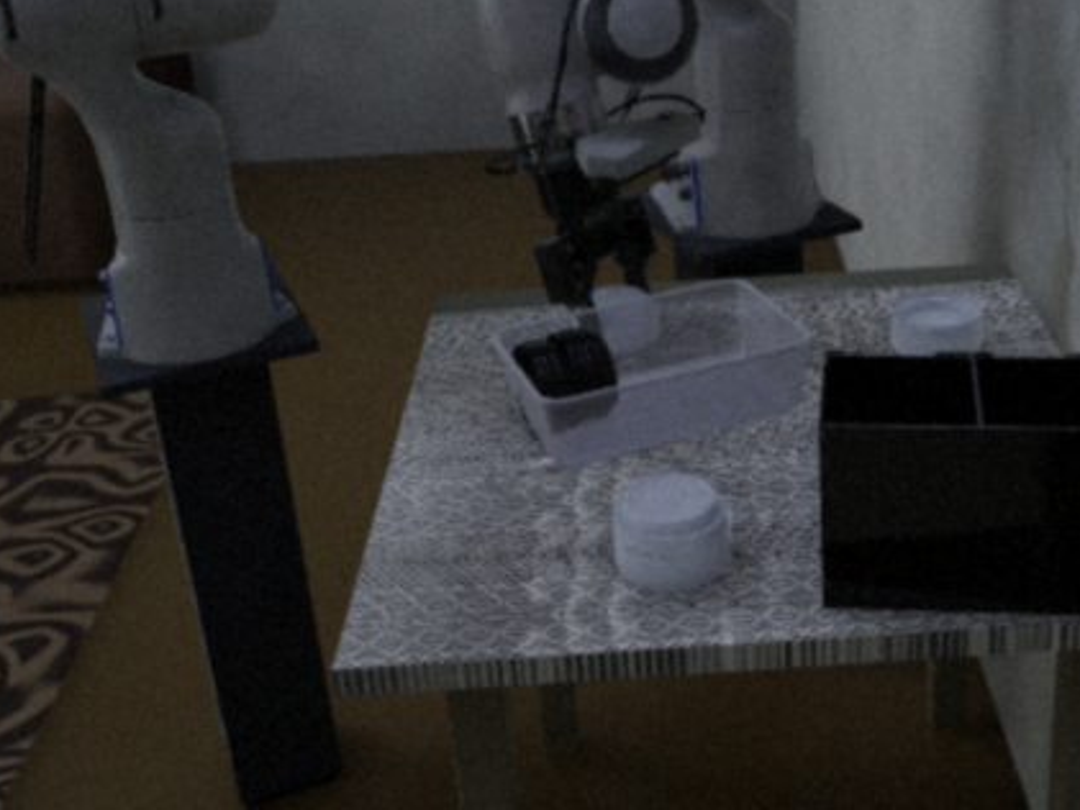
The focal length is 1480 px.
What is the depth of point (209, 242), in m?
1.370
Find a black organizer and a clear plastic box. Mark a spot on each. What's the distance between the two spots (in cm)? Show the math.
Black organizer: at (904, 437), depth ≈ 94.9 cm
Clear plastic box: at (665, 388), depth ≈ 120.7 cm
Difference in the image plane ≈ 16.2 cm
Depth difference = 120.7 − 94.9 = 25.8 cm
Straight-line distance = √(difference in the image plane² + depth difference²) = √(16.2² + 25.8²) = 30.5 cm
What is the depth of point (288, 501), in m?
1.537
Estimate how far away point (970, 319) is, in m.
1.363
